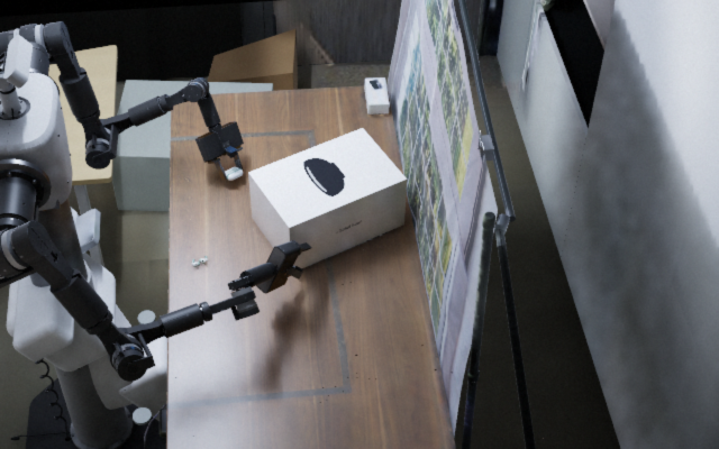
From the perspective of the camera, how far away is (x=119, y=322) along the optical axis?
361.5 cm

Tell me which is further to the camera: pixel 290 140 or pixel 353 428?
pixel 290 140

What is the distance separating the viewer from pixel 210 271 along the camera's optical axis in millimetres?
3370

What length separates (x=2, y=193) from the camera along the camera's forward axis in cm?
276.9

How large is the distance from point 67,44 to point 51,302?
73.4cm

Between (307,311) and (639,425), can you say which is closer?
(307,311)

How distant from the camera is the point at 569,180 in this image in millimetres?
4366

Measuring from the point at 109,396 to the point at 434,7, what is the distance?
1620mm

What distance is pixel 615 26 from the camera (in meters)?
3.683

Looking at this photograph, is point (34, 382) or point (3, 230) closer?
point (3, 230)

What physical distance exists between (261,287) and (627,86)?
4.401 ft

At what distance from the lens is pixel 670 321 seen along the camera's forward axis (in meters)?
3.394

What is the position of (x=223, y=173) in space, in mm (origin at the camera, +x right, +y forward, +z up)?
(-425, 3568, 159)

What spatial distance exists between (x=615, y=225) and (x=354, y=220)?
0.999m

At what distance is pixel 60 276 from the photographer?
2.712m

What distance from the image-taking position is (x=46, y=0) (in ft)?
5.415

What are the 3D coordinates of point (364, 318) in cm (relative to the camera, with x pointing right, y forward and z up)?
(1.4, 325.6, -26.6)
